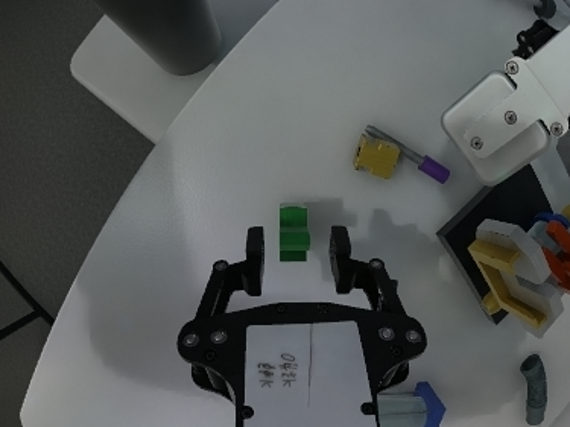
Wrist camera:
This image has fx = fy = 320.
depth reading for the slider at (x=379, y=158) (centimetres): 22.3
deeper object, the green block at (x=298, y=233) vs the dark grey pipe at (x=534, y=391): dark grey pipe
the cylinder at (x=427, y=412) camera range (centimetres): 22.4
